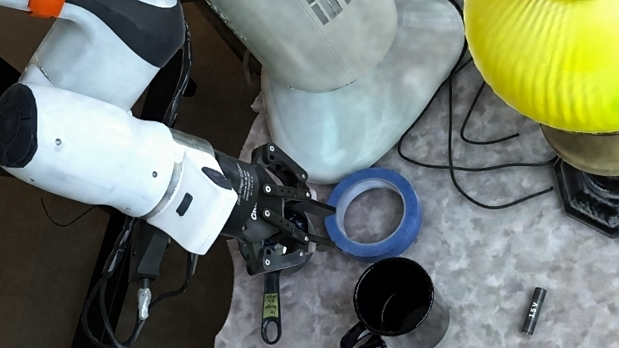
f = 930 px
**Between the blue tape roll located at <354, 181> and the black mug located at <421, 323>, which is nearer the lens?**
the black mug

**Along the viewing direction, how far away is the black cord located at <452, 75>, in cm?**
Around 108.6 cm.

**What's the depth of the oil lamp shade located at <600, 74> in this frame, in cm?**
Around 61.8 cm.

